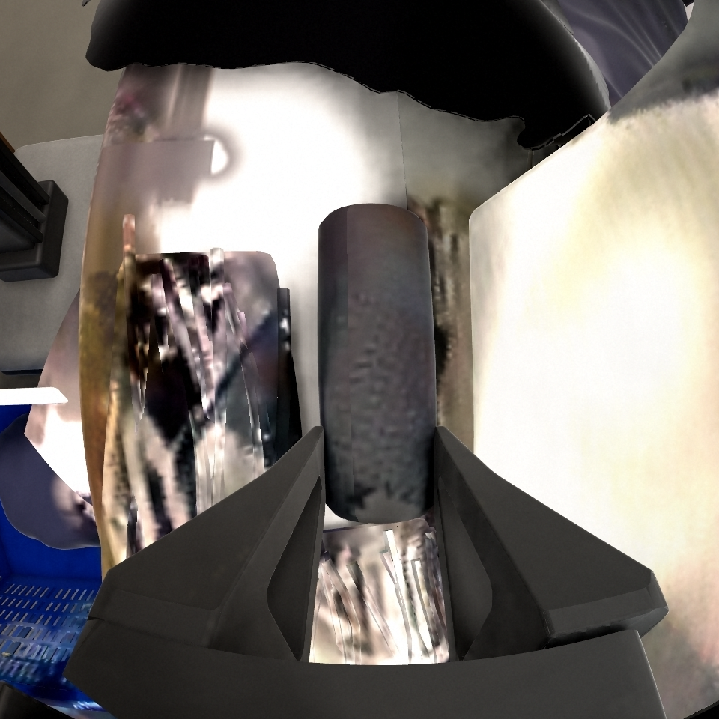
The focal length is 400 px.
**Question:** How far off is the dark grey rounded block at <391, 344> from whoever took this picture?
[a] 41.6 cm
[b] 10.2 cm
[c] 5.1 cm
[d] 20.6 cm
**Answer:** b

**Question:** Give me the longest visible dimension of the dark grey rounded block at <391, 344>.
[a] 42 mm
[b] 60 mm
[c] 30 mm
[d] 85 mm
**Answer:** d

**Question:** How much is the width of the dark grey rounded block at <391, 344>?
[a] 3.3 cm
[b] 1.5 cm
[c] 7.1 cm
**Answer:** a

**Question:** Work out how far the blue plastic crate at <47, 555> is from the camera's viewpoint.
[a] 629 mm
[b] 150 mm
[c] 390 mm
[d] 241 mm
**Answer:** a

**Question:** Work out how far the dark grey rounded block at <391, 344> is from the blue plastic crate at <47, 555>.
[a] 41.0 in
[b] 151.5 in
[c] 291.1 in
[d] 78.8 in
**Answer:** a

